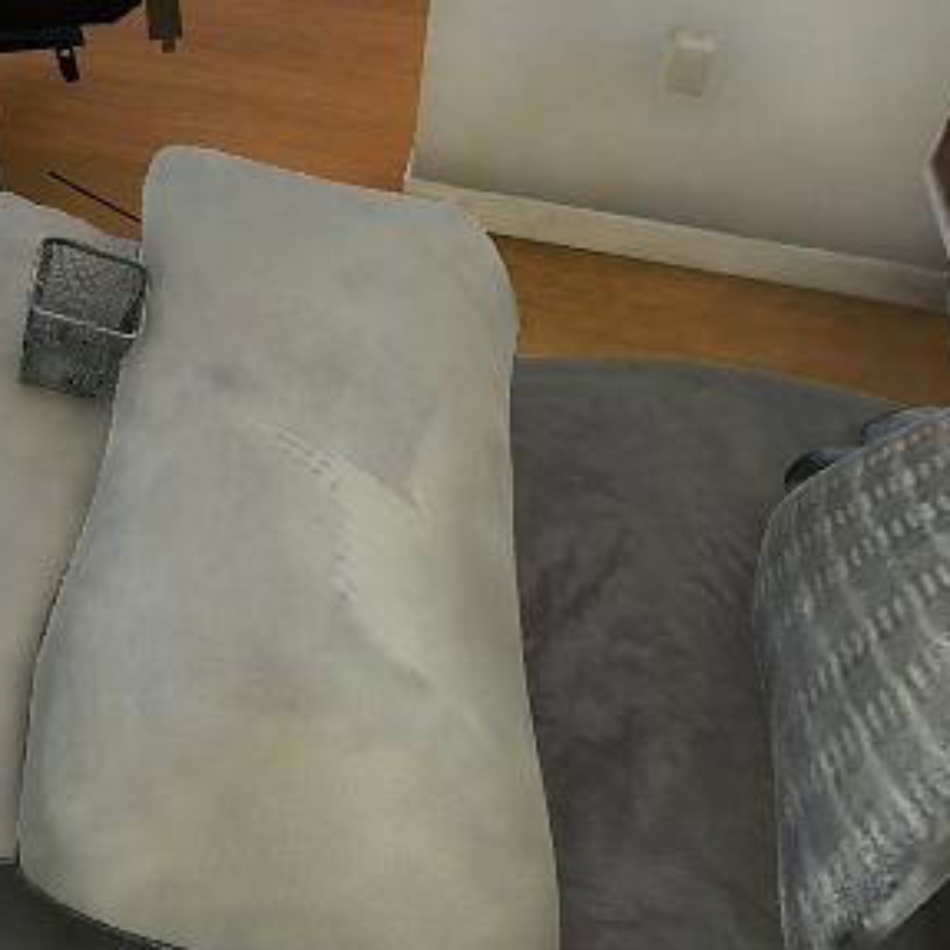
Tell me how wide the gray pen holder is.
about 92 millimeters
how far the gray pen holder at (61, 375) from the light gray pillow at (220, 663)
about 385 millimeters
How far does the gray pen holder extend at its longest?
about 136 millimeters
